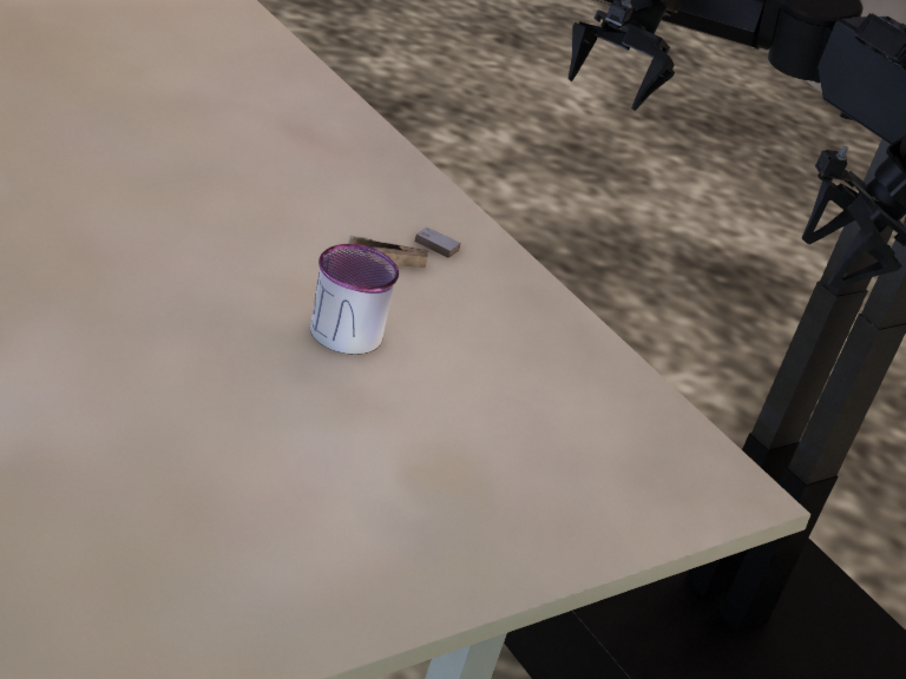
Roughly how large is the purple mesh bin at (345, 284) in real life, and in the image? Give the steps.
Physical size ~ 12.5 cm
Opposite edges: (347, 353), (361, 245)
Apparent size = sqrt((361 - 347)**2 + (353 - 245)**2) = 109 px
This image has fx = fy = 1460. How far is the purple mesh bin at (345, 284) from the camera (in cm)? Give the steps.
Distance from the camera = focal length * physical size / apparent size = 1460 * 12.5 / 109 = 167.4 cm
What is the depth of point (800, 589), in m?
2.75
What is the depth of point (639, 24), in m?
1.98
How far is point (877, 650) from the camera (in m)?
2.66
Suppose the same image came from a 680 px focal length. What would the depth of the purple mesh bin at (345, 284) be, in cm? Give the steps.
Distance from the camera = focal length * physical size / apparent size = 680 * 12.5 / 109 = 78.0 cm
